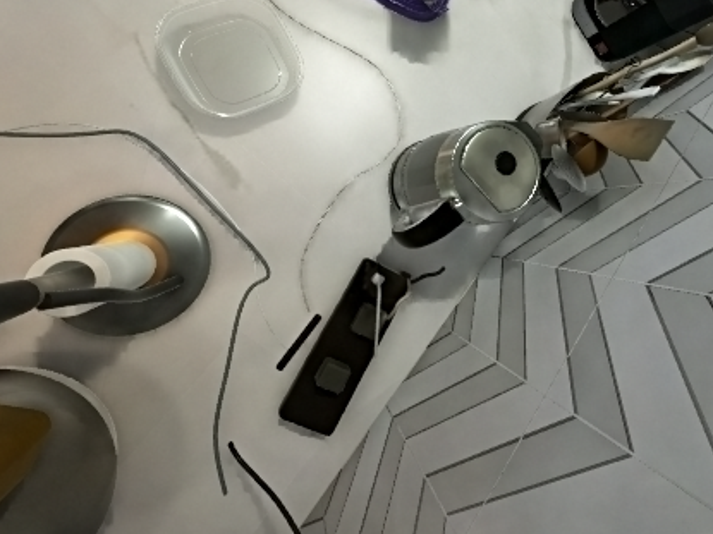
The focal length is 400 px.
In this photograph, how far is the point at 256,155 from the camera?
0.620 m

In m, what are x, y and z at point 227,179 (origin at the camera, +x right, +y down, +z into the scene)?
(-0.170, -0.140, 0.620)

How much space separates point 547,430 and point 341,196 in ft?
1.402

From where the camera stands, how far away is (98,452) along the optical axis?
629mm

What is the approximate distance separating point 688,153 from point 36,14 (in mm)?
858

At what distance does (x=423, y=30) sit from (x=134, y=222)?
1.733 ft

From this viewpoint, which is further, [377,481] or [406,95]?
[406,95]

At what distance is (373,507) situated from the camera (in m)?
0.568

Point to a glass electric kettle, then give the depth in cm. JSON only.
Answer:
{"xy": [478, 163], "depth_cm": 42.7}

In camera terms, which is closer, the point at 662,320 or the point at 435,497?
the point at 662,320

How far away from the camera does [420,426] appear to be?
581 mm

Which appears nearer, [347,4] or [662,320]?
[662,320]

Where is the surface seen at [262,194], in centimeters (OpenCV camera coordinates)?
(-12.5, -12.0, 63.0)

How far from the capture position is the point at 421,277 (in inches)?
26.44

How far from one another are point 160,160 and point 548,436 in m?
0.587

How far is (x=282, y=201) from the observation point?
0.635 m

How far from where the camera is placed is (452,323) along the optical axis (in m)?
0.670

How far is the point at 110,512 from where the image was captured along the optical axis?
660mm

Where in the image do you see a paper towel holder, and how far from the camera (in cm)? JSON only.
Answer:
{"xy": [146, 251], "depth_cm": 58.4}

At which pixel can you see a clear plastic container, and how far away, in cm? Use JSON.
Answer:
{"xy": [258, 60], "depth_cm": 59.9}
